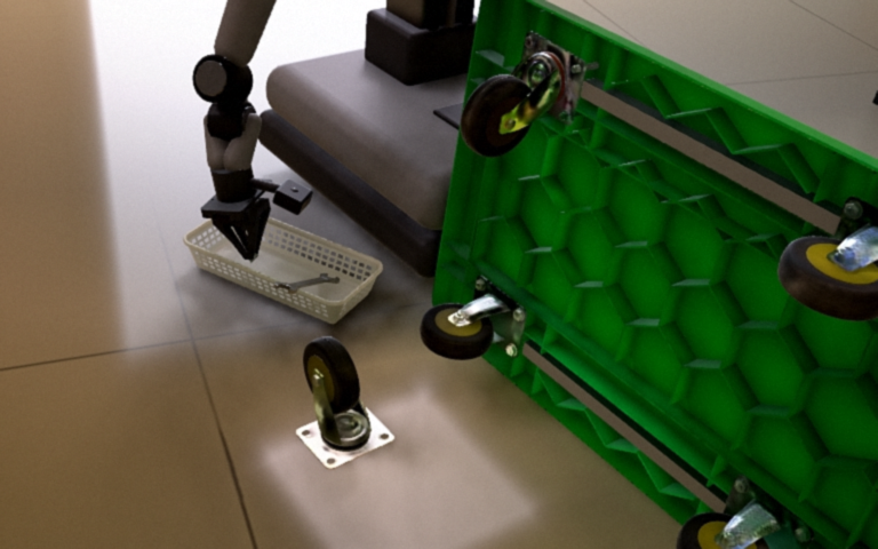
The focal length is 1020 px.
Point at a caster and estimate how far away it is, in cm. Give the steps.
Location: (497, 121)
Edges: (479, 154), (572, 53)
Span in the image = √((572 − 479)² + (154 − 53)²) = 137 px
Actual span ≈ 14.9 cm
Distance from the camera = focal length × actual span ÷ span in the image = 1020 × 14.9 ÷ 137 = 110.9 cm
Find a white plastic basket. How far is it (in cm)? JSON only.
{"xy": [224, 265], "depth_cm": 144.4}
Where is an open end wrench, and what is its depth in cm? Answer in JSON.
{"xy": [292, 288], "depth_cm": 134.7}
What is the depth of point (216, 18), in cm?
229.9
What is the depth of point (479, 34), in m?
1.233
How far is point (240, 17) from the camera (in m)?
1.324
